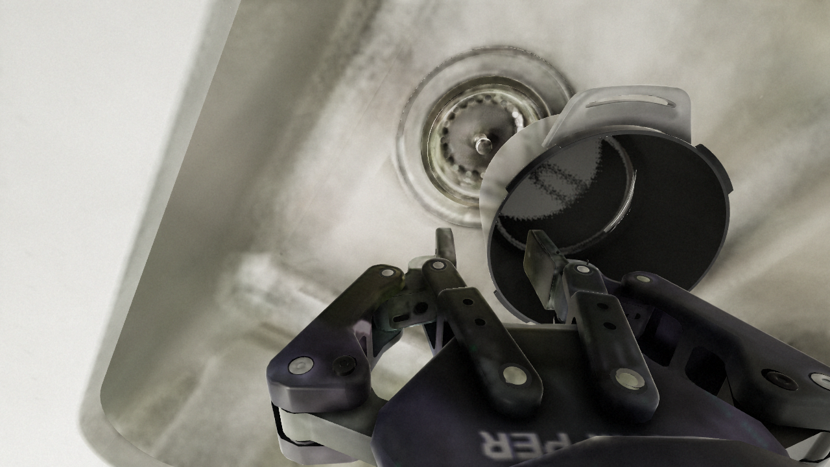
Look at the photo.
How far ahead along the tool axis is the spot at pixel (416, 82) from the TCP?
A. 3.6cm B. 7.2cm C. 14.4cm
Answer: B.
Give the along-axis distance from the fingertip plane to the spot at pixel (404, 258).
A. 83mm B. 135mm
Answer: A.
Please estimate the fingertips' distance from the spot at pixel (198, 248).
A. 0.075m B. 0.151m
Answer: B.
